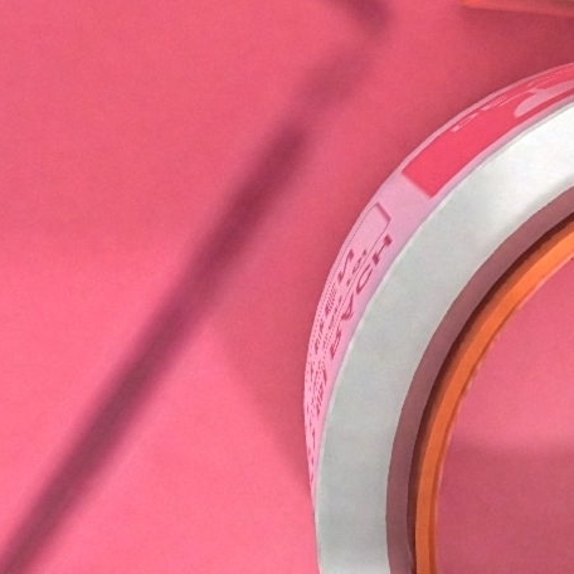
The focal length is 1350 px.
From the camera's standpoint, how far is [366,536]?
0.142 meters

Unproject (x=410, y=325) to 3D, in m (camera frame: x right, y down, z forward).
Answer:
(0.013, 0.004, 0.139)

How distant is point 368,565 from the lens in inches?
5.62

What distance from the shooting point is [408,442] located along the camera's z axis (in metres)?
0.140

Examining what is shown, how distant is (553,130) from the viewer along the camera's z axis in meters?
0.136

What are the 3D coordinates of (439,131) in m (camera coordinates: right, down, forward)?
(0.020, -0.021, 0.180)

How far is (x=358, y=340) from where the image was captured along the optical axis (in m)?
0.139

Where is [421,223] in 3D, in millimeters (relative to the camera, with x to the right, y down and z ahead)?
(14, -7, 138)

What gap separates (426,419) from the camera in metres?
0.142

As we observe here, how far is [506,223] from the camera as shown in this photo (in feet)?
0.450

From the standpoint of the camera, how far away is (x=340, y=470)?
14.1 cm

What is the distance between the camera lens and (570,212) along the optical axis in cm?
13.7
